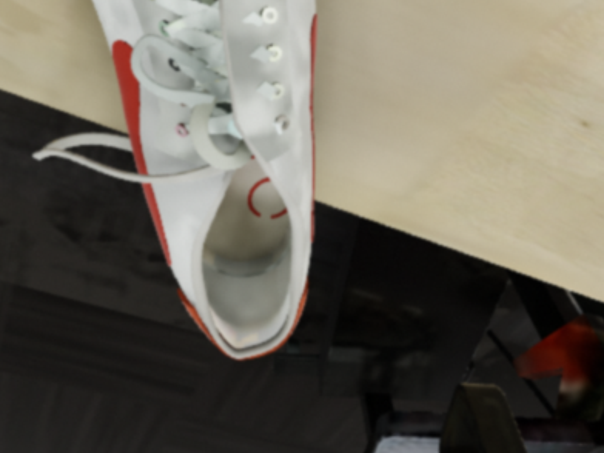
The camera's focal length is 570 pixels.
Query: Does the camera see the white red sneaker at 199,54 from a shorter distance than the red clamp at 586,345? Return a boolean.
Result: true
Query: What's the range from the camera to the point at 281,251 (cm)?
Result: approx. 28.5 centimetres
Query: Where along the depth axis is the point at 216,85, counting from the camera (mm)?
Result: approx. 180 millimetres
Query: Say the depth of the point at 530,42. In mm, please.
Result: approx. 245 millimetres
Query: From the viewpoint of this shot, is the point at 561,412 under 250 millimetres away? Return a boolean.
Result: false
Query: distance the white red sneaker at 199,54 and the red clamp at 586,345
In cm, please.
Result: approx. 48.7 centimetres
